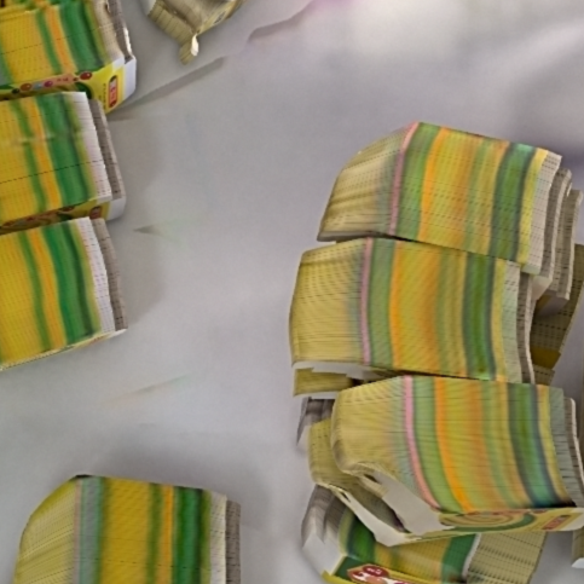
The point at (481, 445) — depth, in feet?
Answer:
About 5.0 feet
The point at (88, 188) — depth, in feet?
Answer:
About 5.6 feet
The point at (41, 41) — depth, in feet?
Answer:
About 5.7 feet
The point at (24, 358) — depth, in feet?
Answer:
About 5.4 feet
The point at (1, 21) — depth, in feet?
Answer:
About 5.7 feet
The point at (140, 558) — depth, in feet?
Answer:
About 5.2 feet
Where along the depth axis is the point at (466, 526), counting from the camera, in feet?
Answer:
About 5.0 feet
